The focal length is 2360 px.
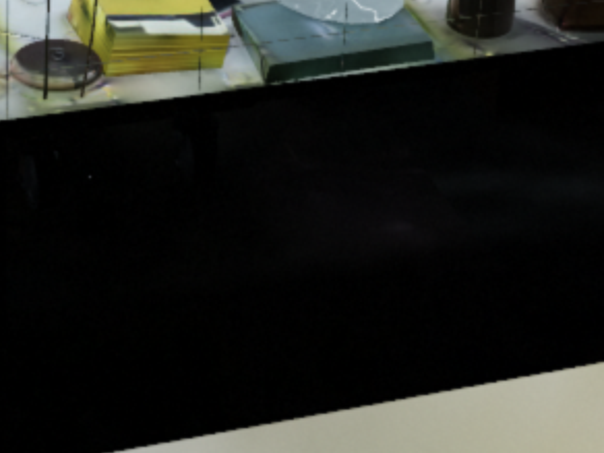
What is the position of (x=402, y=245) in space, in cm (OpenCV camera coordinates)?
(20.6, 3.8, 484.4)

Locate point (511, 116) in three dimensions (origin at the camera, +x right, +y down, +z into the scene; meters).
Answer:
(0.474, -0.248, 5.315)

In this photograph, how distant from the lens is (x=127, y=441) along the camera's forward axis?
4.245 m

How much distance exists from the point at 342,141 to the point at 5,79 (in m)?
1.433

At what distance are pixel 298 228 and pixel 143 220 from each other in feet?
1.051

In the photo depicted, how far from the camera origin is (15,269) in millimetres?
4674

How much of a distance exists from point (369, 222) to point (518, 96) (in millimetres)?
599

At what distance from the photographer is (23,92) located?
3.832m

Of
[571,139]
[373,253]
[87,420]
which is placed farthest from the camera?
[571,139]

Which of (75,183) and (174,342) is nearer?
(174,342)

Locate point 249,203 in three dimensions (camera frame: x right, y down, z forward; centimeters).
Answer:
(-11.0, -4.8, 493.6)

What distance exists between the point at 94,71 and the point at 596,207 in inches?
59.80

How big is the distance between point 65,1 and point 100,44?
0.218 metres

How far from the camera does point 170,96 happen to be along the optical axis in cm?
385.4

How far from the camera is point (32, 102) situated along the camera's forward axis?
3.806m

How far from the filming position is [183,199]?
16.181 ft

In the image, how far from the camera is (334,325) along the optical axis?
4.589 metres

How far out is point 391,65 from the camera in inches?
157.07

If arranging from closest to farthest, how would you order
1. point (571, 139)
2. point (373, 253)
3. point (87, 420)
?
point (87, 420)
point (373, 253)
point (571, 139)

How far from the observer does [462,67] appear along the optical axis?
13.336 feet

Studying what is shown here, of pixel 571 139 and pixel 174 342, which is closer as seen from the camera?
pixel 174 342

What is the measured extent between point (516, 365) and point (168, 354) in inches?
26.23
